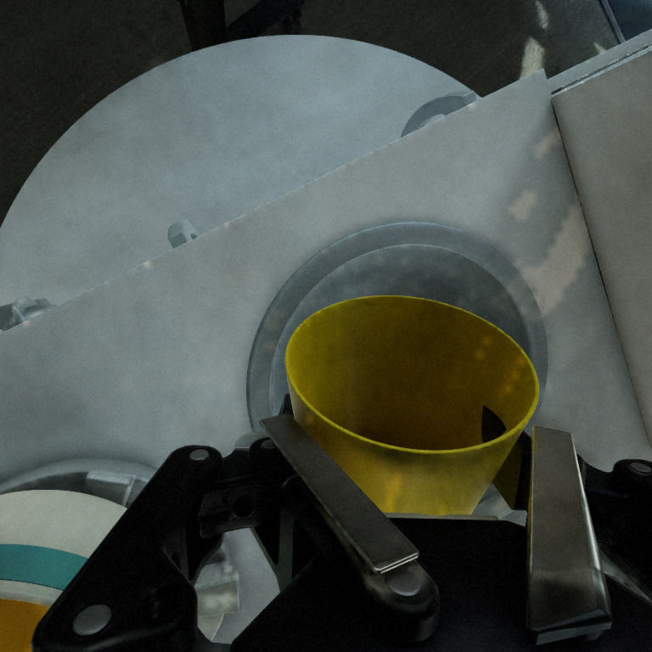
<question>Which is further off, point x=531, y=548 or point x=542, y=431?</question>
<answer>point x=542, y=431</answer>
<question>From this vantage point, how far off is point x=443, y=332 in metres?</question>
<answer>0.164 metres</answer>
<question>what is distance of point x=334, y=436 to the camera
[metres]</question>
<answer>0.110 metres</answer>
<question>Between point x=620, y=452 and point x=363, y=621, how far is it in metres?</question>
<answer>0.261 metres</answer>
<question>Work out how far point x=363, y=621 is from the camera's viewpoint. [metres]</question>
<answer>0.068 metres</answer>
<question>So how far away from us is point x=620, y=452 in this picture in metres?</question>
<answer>0.260 metres</answer>
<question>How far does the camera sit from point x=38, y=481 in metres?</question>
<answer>0.182 metres</answer>
